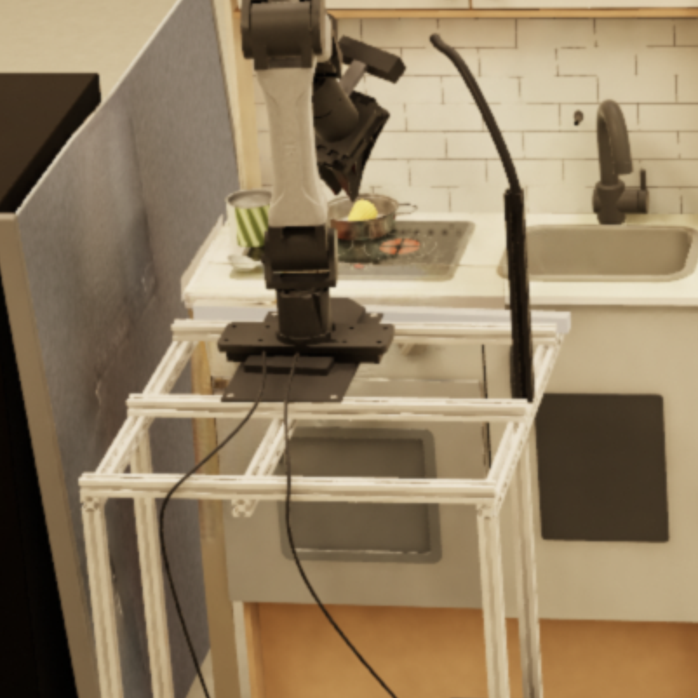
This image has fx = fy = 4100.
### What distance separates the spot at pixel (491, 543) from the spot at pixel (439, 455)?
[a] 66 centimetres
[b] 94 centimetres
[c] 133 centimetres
[a]

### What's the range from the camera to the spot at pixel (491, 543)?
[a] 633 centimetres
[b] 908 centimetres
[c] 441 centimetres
[c]

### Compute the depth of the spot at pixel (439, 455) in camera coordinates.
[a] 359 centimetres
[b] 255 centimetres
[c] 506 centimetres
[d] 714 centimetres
[c]

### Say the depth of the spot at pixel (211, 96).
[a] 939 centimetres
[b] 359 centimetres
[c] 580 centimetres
[c]

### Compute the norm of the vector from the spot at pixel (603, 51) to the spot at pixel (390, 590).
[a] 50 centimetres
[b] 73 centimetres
[b]

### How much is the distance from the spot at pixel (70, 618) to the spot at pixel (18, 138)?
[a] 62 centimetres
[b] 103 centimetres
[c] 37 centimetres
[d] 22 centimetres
[a]

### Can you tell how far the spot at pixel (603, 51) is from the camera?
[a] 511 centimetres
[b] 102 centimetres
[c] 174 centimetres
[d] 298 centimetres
[a]

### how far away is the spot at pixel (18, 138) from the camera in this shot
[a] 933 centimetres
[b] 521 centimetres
[b]

